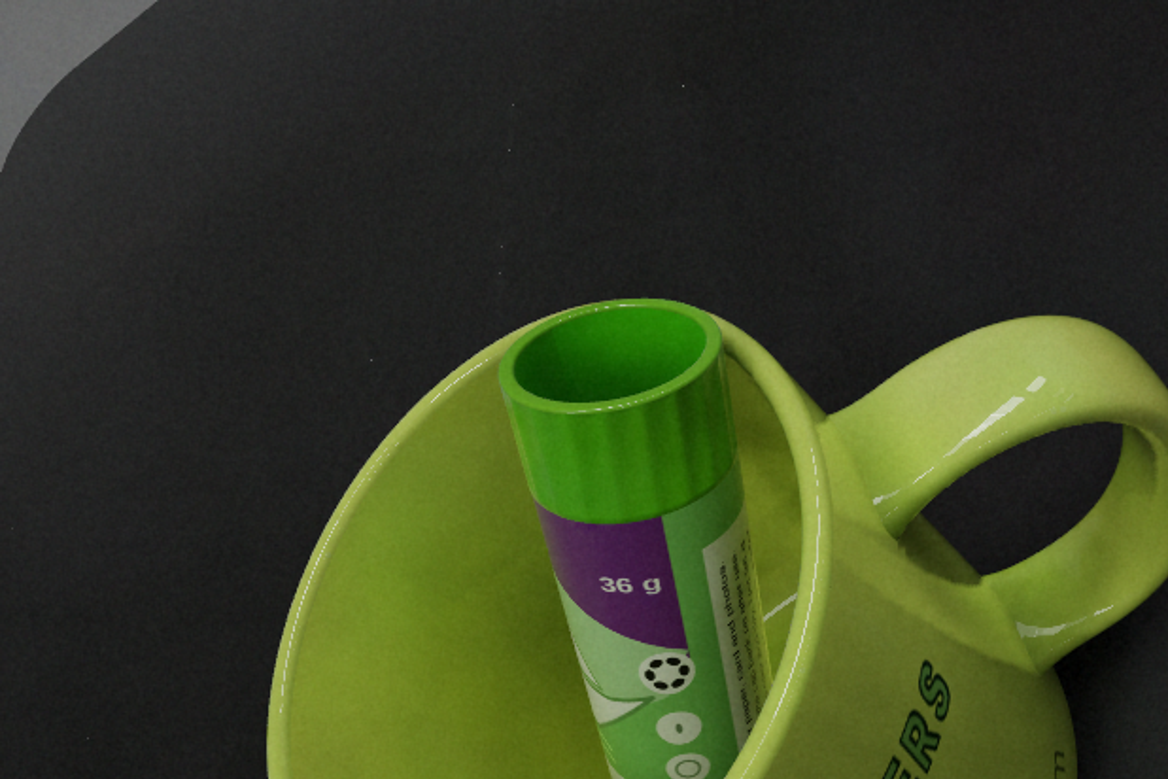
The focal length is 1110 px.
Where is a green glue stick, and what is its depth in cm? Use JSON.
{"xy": [628, 415], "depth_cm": 11.9}
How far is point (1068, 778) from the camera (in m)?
0.176
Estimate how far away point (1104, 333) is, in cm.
13.9
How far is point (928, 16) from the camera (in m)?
0.286
